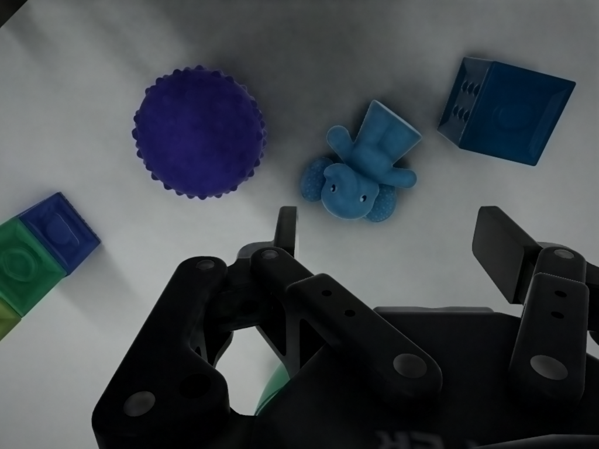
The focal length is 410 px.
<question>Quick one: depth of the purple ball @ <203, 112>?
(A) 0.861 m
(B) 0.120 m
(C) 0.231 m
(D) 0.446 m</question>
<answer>(C) 0.231 m</answer>
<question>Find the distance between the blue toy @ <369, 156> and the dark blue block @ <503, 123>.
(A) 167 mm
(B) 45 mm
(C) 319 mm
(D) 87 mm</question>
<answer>(D) 87 mm</answer>
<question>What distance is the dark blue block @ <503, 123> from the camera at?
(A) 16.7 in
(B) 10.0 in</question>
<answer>(B) 10.0 in</answer>
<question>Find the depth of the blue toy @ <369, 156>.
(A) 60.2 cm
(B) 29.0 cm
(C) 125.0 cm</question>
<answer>(B) 29.0 cm</answer>
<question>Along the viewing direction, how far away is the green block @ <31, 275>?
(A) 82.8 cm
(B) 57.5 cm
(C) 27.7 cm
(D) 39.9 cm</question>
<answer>(C) 27.7 cm</answer>
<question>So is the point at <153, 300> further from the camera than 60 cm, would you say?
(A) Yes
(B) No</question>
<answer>(B) No</answer>
